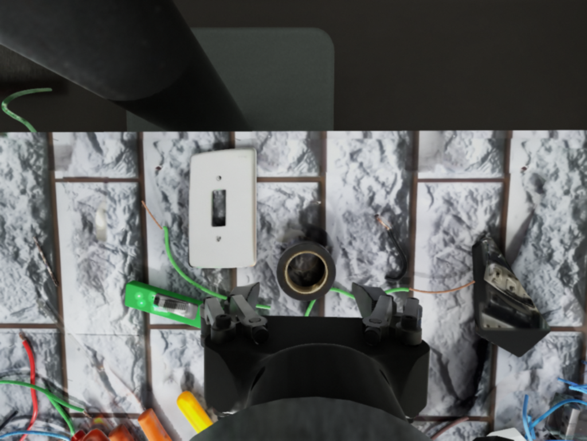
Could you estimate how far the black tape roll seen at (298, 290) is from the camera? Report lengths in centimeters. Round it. 28
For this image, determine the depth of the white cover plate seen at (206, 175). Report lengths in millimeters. 279
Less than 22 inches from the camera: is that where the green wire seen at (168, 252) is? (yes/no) Yes
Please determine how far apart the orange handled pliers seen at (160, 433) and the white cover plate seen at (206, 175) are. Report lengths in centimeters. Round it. 27
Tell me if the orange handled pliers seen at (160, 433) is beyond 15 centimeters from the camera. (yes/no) Yes
